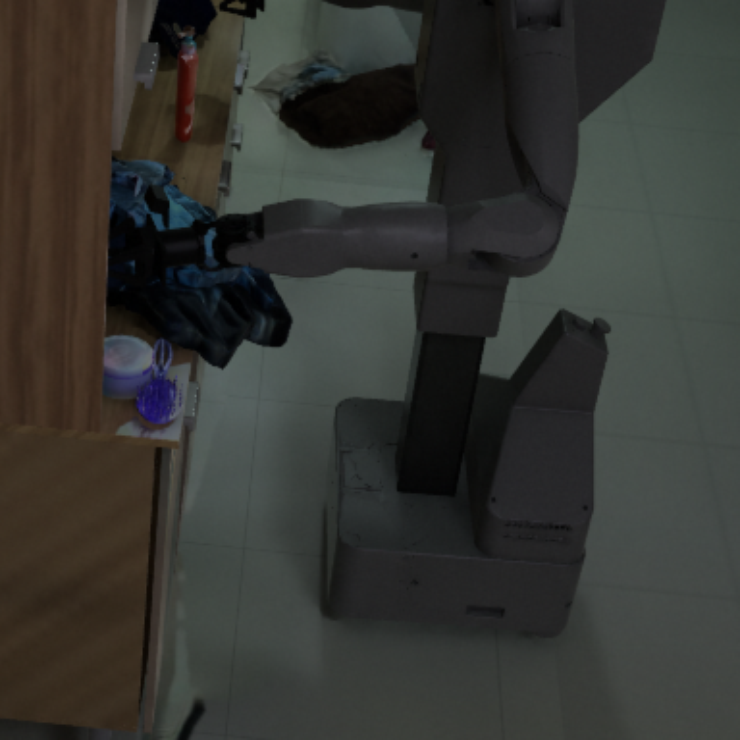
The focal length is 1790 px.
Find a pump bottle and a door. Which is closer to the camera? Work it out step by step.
Pump bottle: at (189, 76), depth ~ 342.9 cm
Door: at (164, 563), depth ~ 297.4 cm
Depths: 297.4 < 342.9
Closer to the camera: door
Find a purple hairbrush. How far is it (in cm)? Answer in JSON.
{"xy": [153, 397], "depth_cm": 282.5}
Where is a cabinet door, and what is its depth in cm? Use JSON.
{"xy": [126, 64], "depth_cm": 243.0}
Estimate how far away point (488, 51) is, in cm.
306.7
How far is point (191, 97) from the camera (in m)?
3.463
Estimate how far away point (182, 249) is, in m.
2.667
